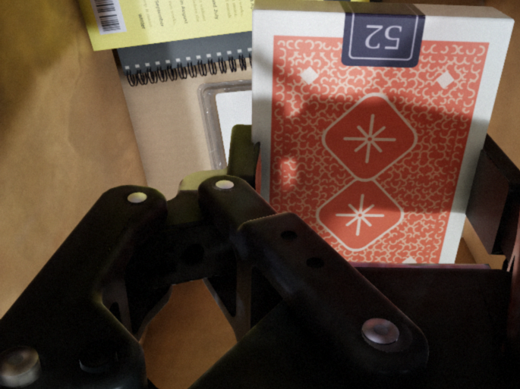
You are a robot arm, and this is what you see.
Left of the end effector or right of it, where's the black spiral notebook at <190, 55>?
left

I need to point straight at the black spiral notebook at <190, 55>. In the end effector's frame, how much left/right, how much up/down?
Left 9.2 cm / down 4.2 cm

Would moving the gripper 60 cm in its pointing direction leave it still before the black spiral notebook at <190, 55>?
No

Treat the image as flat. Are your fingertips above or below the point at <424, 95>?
Below

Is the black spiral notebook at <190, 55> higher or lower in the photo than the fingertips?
Higher

